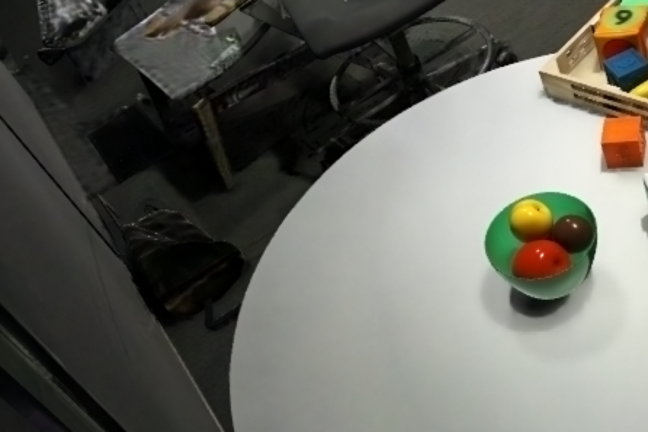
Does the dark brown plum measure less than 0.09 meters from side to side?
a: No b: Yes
b: Yes

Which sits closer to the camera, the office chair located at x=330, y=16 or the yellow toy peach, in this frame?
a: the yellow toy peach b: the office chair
a: the yellow toy peach

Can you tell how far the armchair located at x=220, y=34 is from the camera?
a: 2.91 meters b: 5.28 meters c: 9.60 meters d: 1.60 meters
a: 2.91 meters

